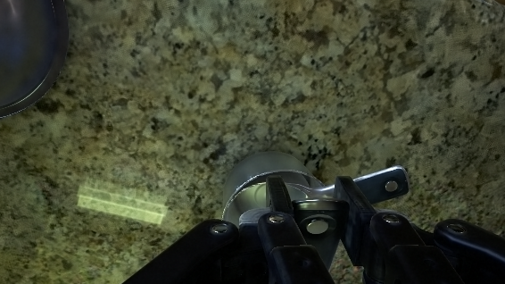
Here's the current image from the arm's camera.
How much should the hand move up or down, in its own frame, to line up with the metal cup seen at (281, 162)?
down: 24 mm
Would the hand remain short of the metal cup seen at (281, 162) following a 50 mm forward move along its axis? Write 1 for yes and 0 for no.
1
